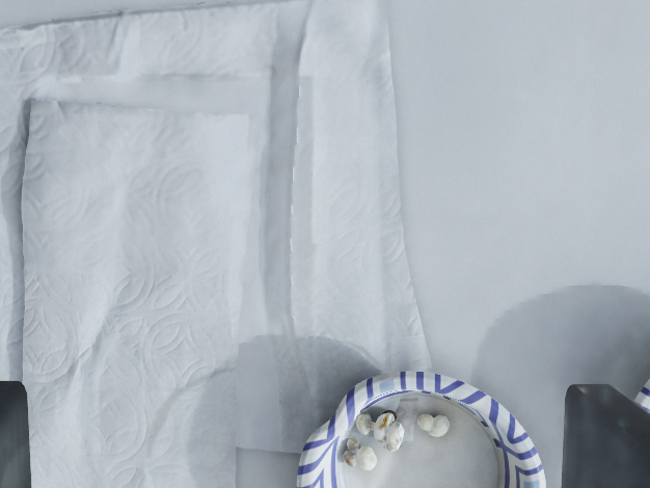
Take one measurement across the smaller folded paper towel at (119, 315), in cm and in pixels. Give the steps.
Real size ≈ 15.1 cm
Edge pixels: (25, 309), (238, 323)
Size in pixels = √((238 - 25)² + (323 - 309)²) = 213 px
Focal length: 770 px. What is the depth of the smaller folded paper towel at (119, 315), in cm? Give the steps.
Depth = focal length · real size / size in pixels = 770 · 15.1 / 213 = 54.6 cm
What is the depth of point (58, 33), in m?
0.511
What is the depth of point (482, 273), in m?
0.478
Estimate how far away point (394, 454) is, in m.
0.497
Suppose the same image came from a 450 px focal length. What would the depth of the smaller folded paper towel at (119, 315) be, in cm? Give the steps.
Depth = focal length · real size / size in pixels = 450 · 15.1 / 213 = 31.9 cm
